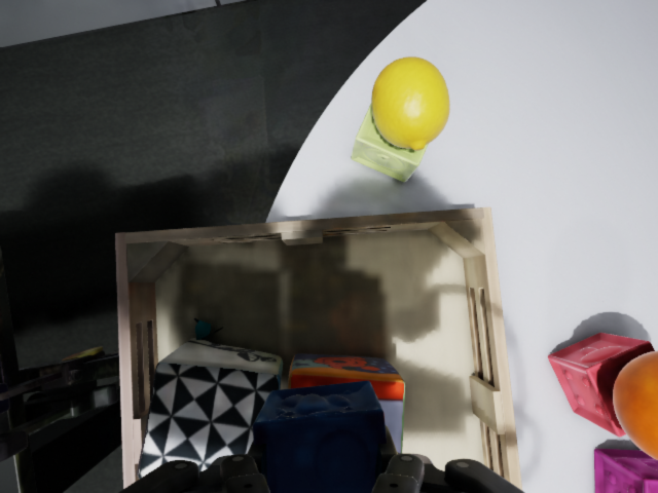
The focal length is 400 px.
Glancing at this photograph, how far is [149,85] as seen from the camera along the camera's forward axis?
1123mm

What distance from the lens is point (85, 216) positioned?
3.569 feet

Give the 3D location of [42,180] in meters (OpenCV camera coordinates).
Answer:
(-0.776, -0.180, 1.093)

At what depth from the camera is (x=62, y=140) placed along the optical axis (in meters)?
1.104

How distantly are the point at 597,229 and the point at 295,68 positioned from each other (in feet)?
3.203

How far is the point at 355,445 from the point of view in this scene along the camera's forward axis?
16.5 cm

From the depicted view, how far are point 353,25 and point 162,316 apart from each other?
1.088 meters

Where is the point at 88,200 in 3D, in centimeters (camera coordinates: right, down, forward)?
(-65.0, -12.4, 109.2)

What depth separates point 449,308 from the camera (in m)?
0.347

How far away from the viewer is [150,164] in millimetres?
1104

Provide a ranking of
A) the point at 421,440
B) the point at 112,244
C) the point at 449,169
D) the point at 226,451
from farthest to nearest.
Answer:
1. the point at 112,244
2. the point at 449,169
3. the point at 421,440
4. the point at 226,451

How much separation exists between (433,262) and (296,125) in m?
0.869

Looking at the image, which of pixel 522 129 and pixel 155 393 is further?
pixel 522 129

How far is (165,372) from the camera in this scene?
0.261 metres

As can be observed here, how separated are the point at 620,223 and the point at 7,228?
1332 mm

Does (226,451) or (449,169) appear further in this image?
(449,169)

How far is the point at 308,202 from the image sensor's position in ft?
1.174
